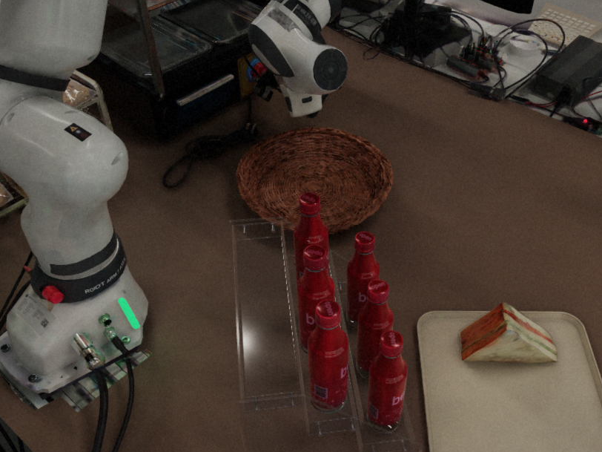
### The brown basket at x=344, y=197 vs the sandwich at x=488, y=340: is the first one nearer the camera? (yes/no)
no

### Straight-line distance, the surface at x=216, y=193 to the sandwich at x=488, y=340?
approx. 611 mm

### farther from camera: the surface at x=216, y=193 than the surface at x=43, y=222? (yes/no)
yes

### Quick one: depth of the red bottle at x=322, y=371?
approx. 768 mm

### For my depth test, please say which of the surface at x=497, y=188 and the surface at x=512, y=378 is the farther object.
the surface at x=497, y=188

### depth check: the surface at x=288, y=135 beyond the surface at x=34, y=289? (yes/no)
yes

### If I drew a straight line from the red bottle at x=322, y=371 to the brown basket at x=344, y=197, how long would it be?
approx. 527 mm

